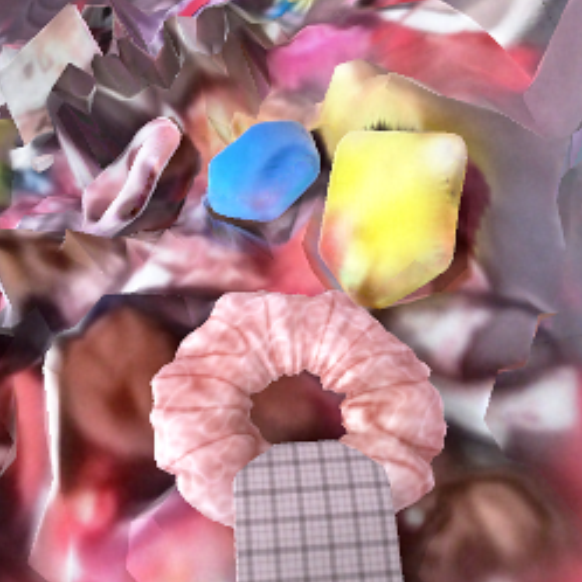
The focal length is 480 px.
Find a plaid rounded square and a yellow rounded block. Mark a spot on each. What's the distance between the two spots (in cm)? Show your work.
Plaid rounded square: pixel (326, 580), depth ≈ 12.0 cm
Yellow rounded block: pixel (400, 251), depth ≈ 16.2 cm
Gap in the image plane ≈ 9.4 cm
Depth gap = 16.2 - 12.0 = 4.2 cm
Total distance = √(gap in the image plane² + depth gap²) = √(9.4² + 4.2²) = 10.3 cm
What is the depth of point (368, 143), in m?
0.170
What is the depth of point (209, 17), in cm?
24.1
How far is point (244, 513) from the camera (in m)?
0.123
